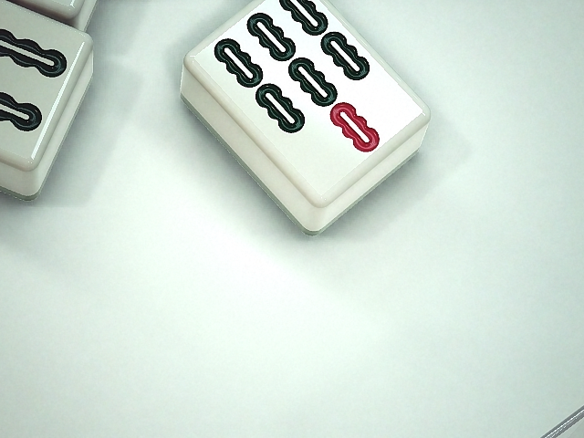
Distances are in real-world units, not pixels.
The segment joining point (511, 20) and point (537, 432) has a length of 4 in.
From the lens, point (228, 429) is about 21 in away.
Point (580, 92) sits 23 in from the camera.
